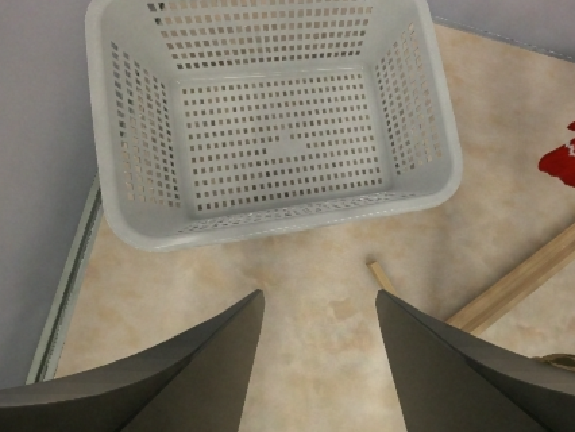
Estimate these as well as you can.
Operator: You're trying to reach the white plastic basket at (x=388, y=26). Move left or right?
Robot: right
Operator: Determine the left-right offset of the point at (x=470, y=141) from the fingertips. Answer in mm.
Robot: 238 to the right
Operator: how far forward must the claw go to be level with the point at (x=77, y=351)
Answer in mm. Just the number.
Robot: 64
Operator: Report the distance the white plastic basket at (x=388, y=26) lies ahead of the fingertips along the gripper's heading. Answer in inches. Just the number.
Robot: 13.1
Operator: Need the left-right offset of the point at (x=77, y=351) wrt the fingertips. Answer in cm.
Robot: 28.5 to the left
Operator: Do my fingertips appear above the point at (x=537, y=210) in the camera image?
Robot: no
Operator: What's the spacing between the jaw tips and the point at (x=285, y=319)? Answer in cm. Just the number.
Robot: 24.0
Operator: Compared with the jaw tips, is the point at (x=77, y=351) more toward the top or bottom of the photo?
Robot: bottom
